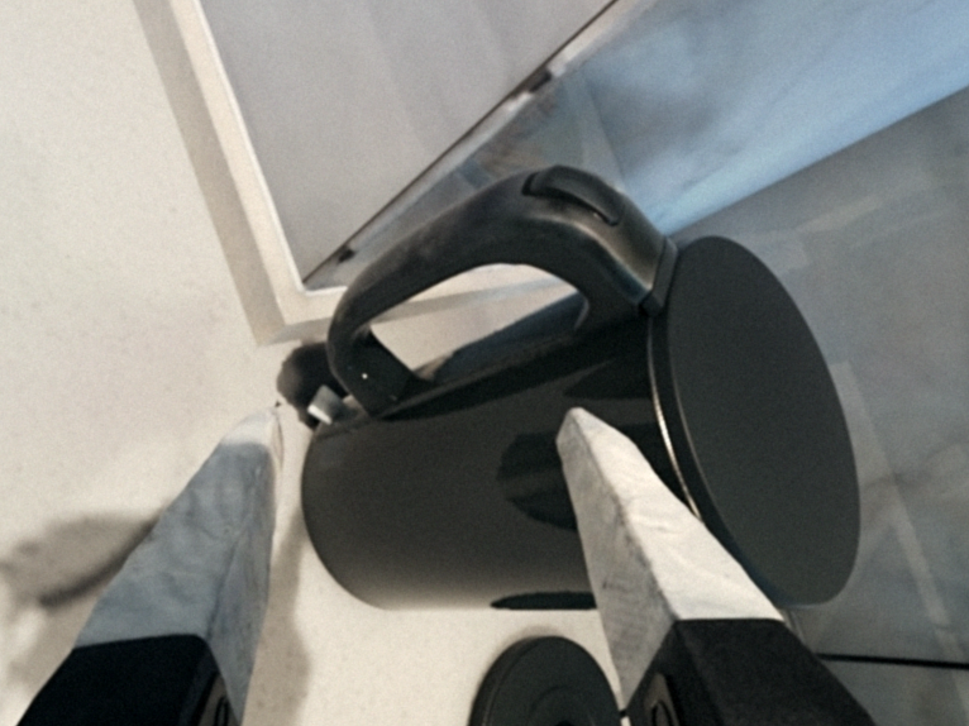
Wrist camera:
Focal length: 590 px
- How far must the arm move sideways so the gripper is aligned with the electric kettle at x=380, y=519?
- left: 11 millimeters
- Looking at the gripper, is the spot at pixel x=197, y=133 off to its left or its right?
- left
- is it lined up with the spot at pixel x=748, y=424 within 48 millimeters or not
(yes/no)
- no
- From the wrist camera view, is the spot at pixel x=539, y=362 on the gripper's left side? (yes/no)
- no
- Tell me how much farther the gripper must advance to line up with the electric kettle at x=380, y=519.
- 98 millimeters
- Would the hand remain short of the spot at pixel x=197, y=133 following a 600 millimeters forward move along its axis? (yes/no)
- no
